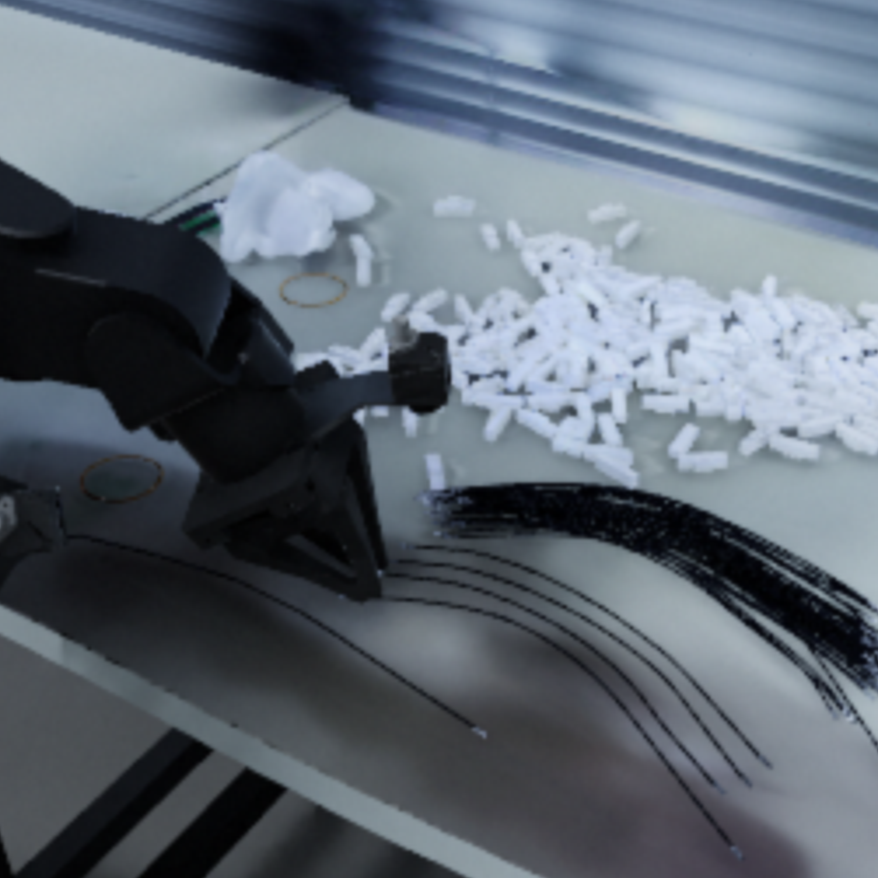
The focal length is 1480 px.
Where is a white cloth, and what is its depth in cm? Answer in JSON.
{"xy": [295, 215], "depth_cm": 103.3}
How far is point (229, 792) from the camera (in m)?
1.384
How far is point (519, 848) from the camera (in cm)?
63.8
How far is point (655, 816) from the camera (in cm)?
65.2
